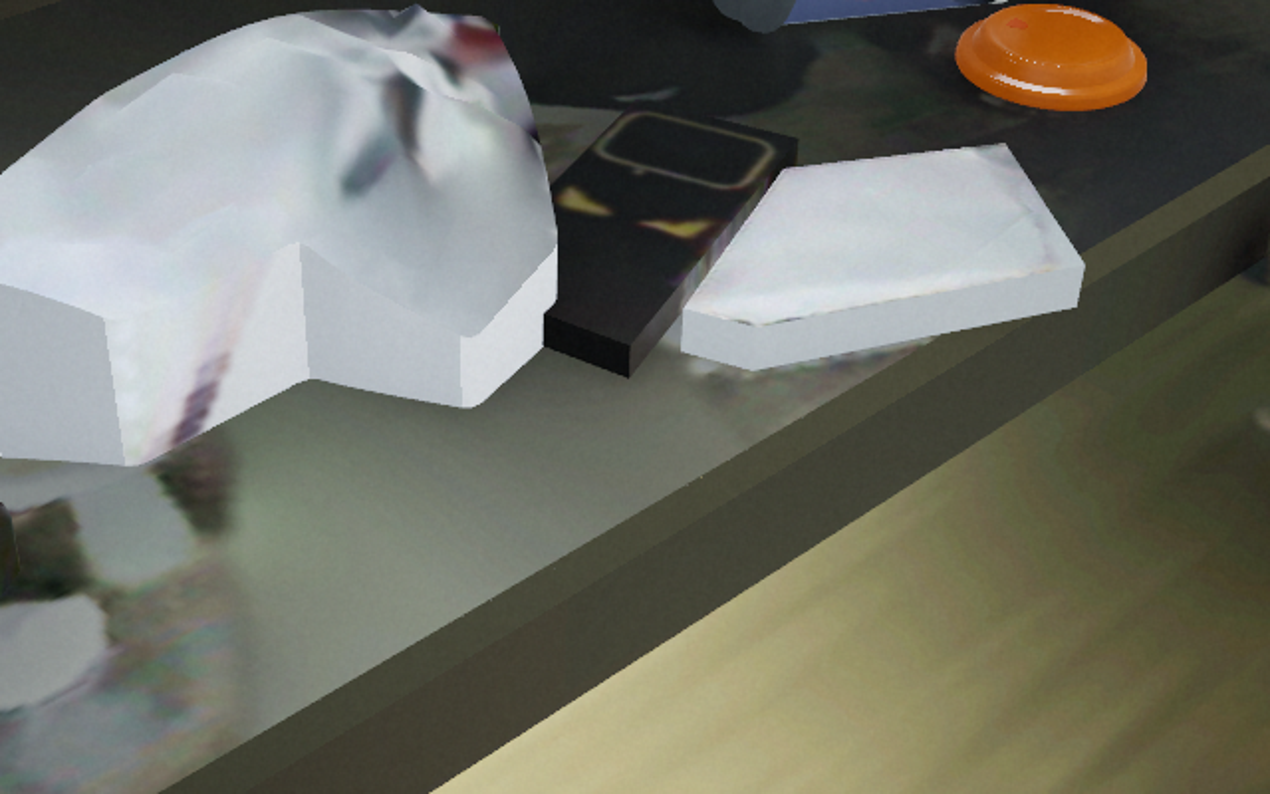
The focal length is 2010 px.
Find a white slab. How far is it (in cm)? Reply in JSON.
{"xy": [872, 278], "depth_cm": 76.8}
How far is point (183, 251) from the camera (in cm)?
67.3
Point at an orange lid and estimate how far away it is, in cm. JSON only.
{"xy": [1003, 62], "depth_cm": 93.2}
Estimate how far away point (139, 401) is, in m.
0.679
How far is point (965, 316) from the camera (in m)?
0.774
